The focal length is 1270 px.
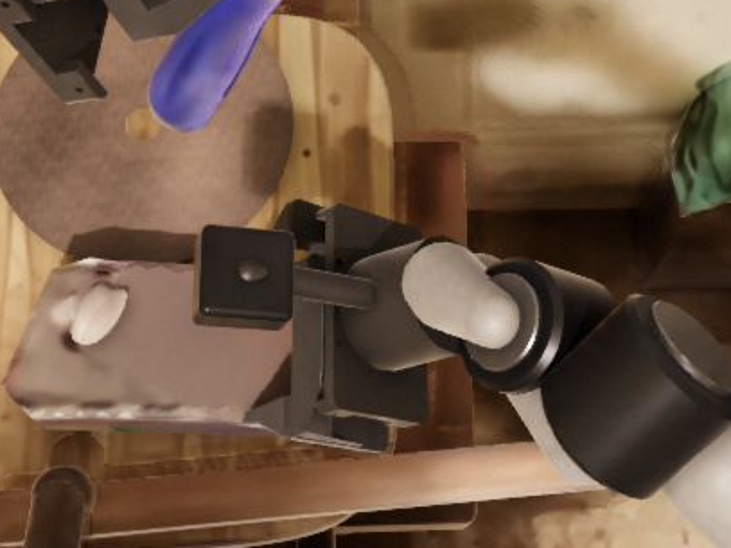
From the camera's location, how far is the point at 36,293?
73.6 centimetres

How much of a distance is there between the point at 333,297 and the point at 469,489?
16.4 centimetres

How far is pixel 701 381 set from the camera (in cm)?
47.9

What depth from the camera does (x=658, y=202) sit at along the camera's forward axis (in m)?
1.72

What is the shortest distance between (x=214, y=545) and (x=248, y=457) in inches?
1.93

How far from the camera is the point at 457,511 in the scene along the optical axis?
901 millimetres

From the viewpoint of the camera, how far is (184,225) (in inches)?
29.33

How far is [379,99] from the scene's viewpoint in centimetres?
77.0

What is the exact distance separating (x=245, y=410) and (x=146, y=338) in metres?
0.07

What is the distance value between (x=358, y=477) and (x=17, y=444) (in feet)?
0.61

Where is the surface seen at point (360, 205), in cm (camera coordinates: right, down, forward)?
(-0.3, -4.1, 75.1)

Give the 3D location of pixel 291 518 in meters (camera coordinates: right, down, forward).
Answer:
(-0.039, 0.130, 0.698)

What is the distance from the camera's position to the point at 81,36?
430 millimetres

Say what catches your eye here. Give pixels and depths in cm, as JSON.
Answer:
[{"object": "long wooden slat", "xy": [458, 471], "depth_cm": 69.1}]

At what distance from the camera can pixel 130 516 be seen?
2.245ft
